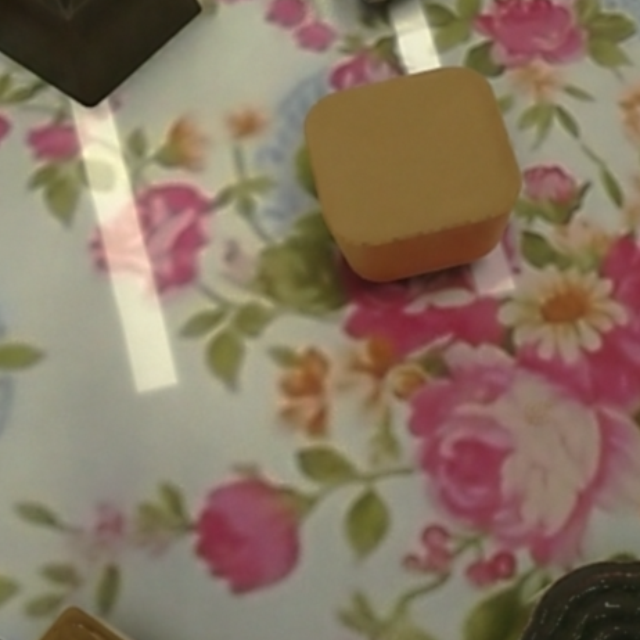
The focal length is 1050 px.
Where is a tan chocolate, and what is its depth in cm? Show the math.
Location: (423, 208)
Edge pixels: (318, 196), (513, 150)
Apparent size = sqrt((513 - 318)^2 + (196 - 150)^2) = 200 px
True size: about 2.7 cm
Depth = focal length * true size / apparent size = 1050 * 2.7 / 200 = 14.2 cm
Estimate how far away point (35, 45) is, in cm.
16.5
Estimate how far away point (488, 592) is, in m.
0.137
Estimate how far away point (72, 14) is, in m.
0.156
